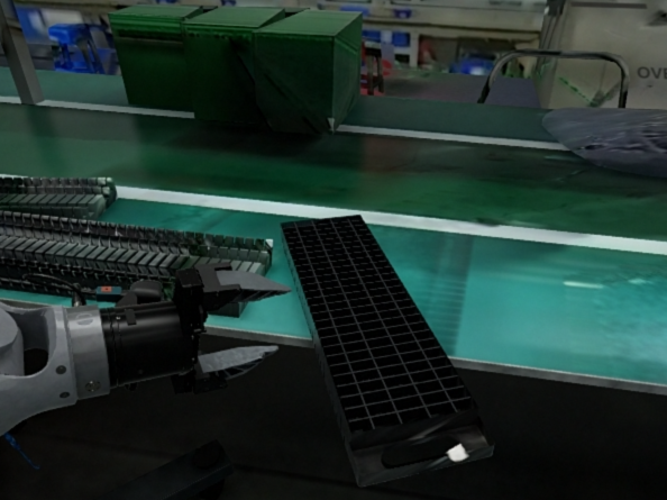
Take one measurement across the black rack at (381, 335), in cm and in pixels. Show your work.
Actual span ≈ 13.2 cm
Edge pixels: (319, 360), (428, 326)
Span in pixels = √((428 - 319)² + (360 - 326)²) = 114 px
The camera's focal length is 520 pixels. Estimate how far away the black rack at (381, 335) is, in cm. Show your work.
Distance from the camera = focal length · actual span / span in pixels = 520 · 13.2 / 114 = 60.2 cm
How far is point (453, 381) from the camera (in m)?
0.527
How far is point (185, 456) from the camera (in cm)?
118.0
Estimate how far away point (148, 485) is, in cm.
111.6
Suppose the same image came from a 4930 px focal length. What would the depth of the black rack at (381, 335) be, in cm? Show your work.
Distance from the camera = focal length · actual span / span in pixels = 4930 · 13.2 / 114 = 570.8 cm
